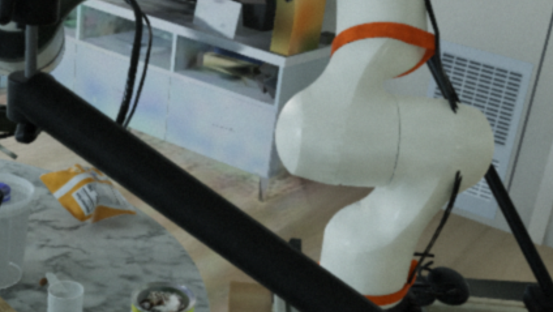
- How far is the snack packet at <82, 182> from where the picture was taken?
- around 138.3 centimeters
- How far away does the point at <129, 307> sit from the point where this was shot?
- around 119.9 centimeters
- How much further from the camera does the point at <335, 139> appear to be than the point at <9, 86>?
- around 40.5 centimeters
